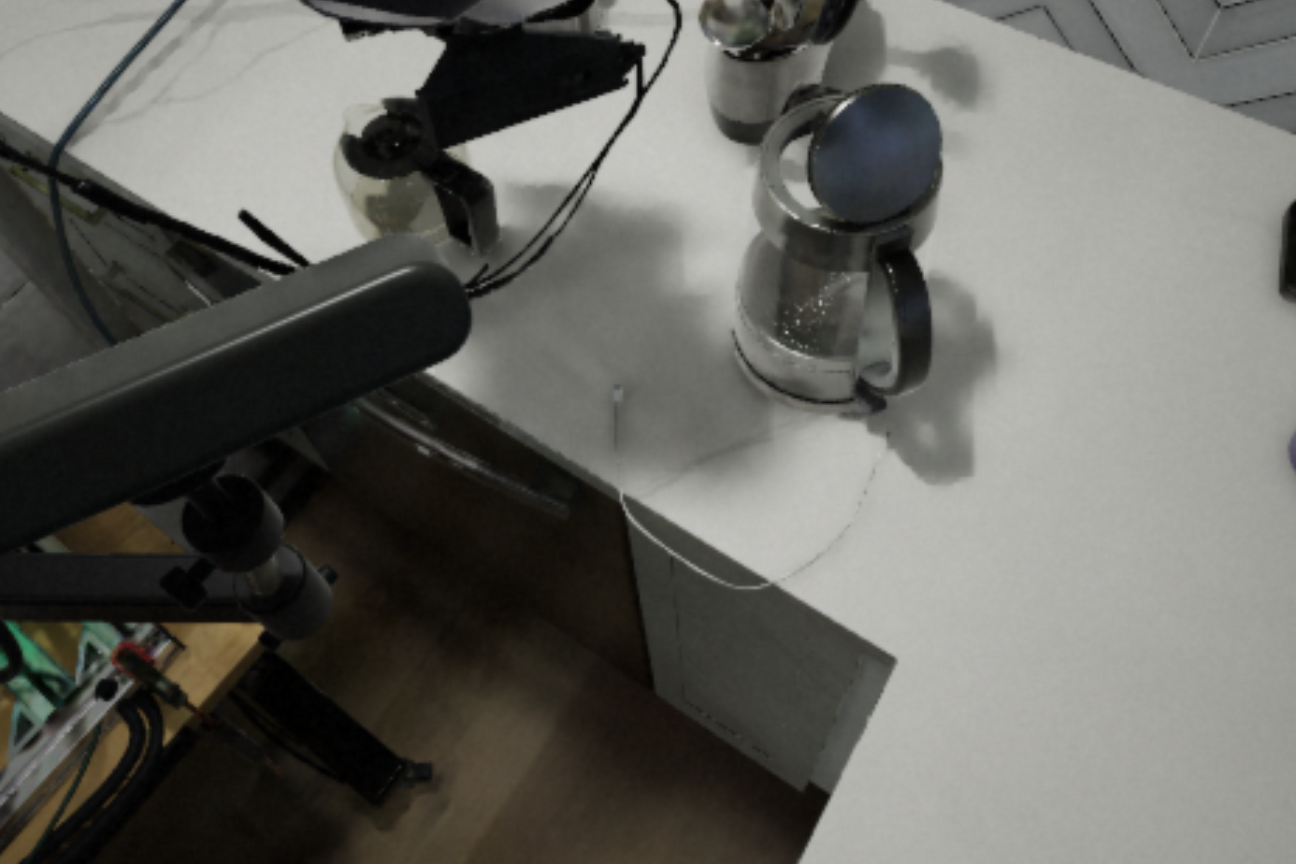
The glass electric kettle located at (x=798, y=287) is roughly 13.5 centimetres across.
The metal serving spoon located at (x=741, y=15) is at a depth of 88.6 centimetres.
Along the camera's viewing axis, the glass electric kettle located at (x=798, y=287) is 80.6 centimetres out.
